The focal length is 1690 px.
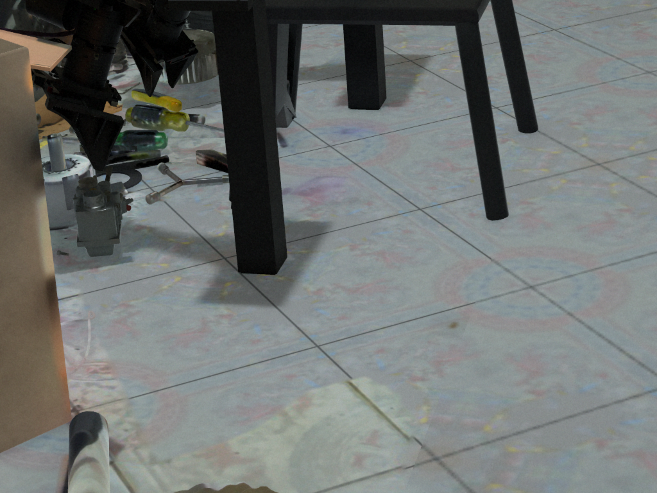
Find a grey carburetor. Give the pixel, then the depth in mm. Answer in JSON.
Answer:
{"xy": [103, 216], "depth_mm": 2242}

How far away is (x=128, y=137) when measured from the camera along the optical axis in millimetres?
2623

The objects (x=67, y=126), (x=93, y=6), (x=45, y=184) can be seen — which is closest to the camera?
(x=93, y=6)

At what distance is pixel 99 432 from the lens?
1.777 metres

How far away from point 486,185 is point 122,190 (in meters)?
0.545

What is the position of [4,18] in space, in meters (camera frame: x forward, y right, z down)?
(2.619, -0.501, -0.352)

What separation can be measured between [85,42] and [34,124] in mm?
456

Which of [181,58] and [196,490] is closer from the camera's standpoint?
[196,490]

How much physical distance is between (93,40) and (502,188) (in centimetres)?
58.1

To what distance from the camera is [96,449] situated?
174.2cm

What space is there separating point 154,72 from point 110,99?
57.0cm

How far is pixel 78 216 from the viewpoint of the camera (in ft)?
7.353

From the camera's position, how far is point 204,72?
2918 mm

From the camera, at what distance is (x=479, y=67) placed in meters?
2.235

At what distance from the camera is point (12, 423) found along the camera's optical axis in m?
1.821

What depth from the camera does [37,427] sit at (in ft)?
6.056

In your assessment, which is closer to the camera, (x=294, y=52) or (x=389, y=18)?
(x=389, y=18)

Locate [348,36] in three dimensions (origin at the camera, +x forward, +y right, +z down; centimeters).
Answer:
(269.3, 3.1, -33.4)

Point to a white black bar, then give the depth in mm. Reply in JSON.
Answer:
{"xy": [96, 468], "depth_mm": 1709}
